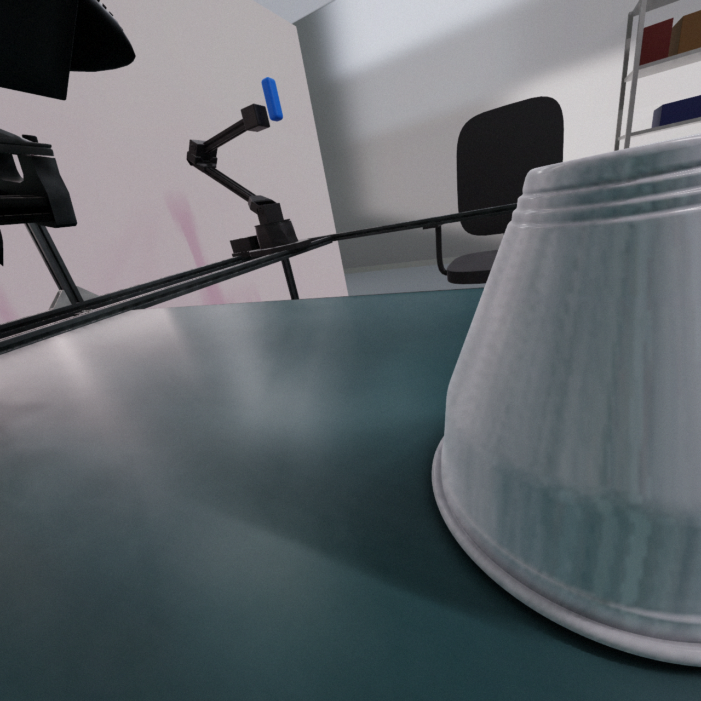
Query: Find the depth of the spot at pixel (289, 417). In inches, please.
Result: 5.9 in
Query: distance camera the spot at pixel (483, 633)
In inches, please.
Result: 2.6 in
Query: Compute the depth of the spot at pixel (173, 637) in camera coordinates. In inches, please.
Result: 3.0 in
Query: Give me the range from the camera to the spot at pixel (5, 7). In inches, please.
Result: 2.8 in
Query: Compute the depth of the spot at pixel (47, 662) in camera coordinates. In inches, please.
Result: 3.0 in
